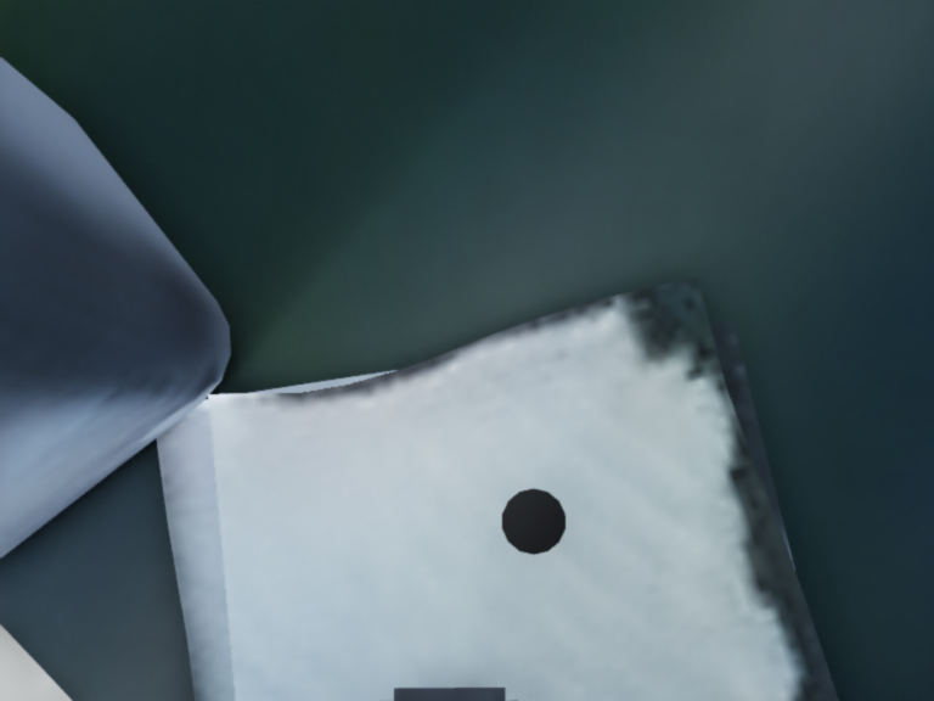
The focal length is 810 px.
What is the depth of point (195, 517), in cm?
12.8
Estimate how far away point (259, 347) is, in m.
0.134
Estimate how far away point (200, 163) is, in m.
0.136
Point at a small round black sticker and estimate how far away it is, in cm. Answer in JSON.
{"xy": [540, 517], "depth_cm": 12.6}
